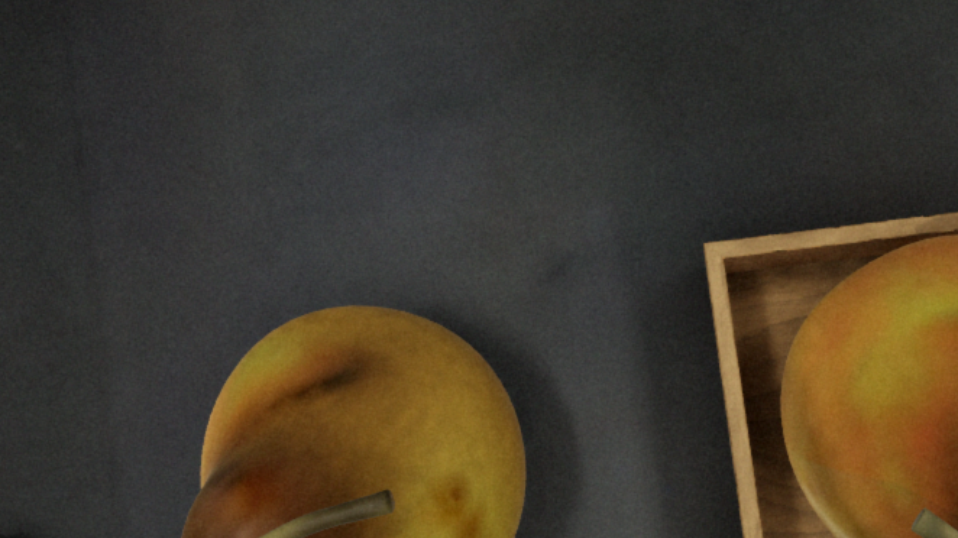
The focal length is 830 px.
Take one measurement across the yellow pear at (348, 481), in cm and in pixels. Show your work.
Real size ≈ 7.0 cm
Edges: (202, 447), (519, 521)
Apparent size = sqrt((519 - 202)^2 + (521 - 447)^2) = 326 px
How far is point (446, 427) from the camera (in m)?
0.177
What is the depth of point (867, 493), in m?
0.151
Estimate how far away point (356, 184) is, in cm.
24.7
